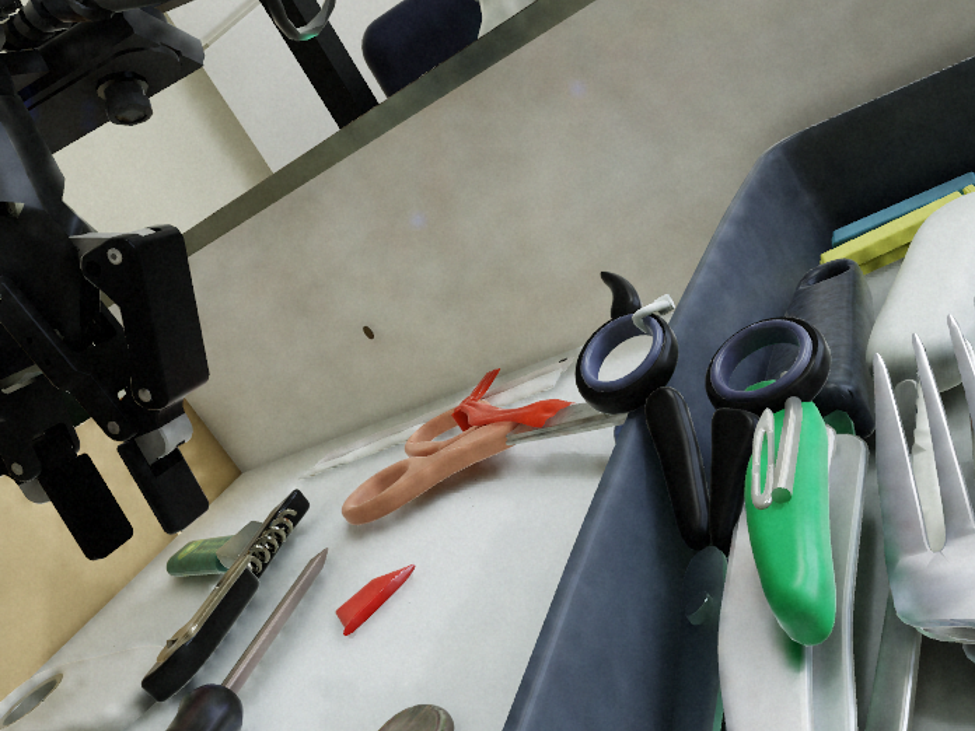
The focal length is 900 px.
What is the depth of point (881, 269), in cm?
32.0
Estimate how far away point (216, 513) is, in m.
0.576
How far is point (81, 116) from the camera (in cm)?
37.8
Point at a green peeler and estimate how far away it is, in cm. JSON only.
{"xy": [797, 500], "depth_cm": 15.8}
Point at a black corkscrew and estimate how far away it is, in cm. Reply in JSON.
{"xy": [212, 622], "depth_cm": 36.1}
